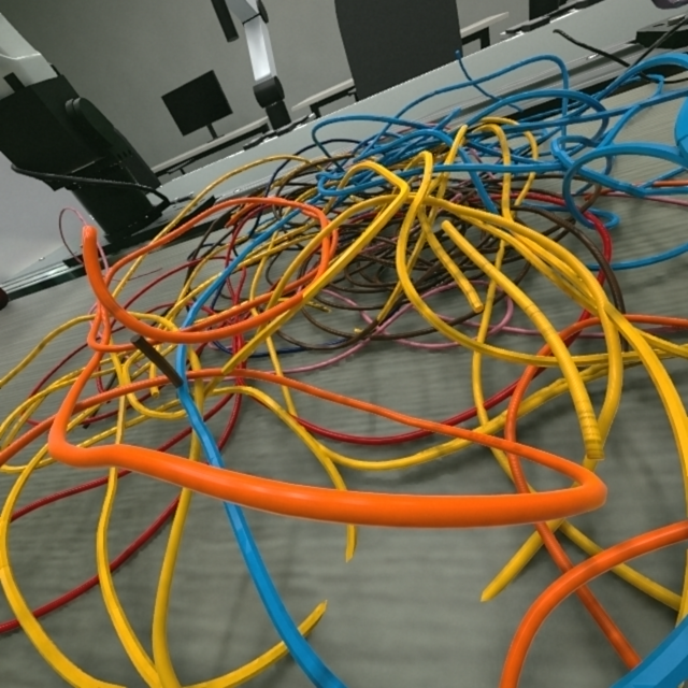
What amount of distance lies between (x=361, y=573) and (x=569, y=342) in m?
0.064

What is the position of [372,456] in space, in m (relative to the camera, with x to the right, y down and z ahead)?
(0.007, 0.026, 0.080)

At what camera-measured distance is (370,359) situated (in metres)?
0.106

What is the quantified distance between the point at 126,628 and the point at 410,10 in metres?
1.921

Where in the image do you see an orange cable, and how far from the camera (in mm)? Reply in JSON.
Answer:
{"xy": [592, 486], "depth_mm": 28}

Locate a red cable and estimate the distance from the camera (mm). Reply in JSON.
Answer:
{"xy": [420, 432], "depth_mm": 77}

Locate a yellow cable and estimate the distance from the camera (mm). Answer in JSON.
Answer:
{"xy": [596, 440], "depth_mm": 42}

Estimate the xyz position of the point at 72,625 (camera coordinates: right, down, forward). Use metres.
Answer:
(-0.059, 0.061, 0.075)

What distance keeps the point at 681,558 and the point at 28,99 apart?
463 mm

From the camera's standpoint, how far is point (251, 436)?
0.099 meters

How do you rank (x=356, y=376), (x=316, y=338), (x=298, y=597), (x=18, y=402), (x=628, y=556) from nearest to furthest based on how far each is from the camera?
(x=628, y=556), (x=298, y=597), (x=356, y=376), (x=316, y=338), (x=18, y=402)

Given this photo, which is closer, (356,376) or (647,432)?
(647,432)

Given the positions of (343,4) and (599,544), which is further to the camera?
(343,4)

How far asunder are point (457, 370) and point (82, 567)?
106 millimetres

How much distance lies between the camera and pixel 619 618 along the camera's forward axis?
0.048 metres

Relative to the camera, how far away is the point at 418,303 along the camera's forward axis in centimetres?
6.2

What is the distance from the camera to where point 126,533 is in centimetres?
8.8

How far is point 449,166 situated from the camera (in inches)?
3.58

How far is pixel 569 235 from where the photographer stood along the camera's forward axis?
0.389ft

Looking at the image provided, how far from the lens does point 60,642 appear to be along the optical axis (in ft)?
0.239
